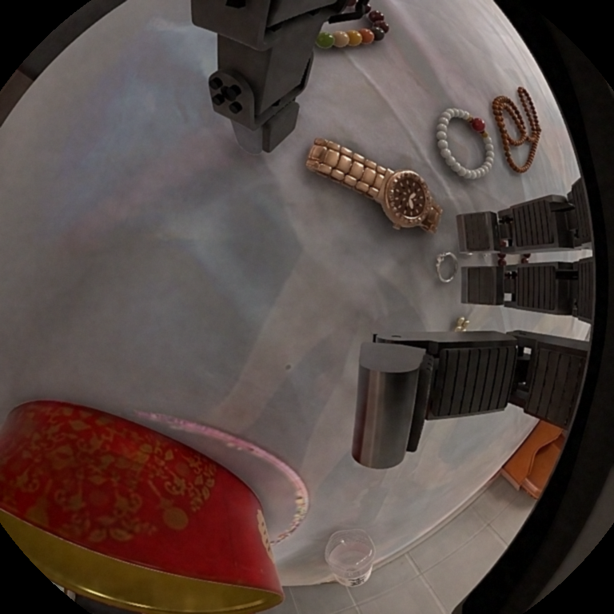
* **sensor-to-rose gold wristwatch at pixel (396,187) distance:** 11.7 cm
* **the clear water bottle at pixel (340,557) camera depth:** 19.4 cm
* **point (100,338) distance to camera:** 10.7 cm
* **3D dist the clear water bottle at pixel (340,557) to the brown bead necklace at pixel (498,104):** 47.3 cm
* **spatial distance point (523,245) to the orange plate holder at pixel (528,449):** 55.7 cm
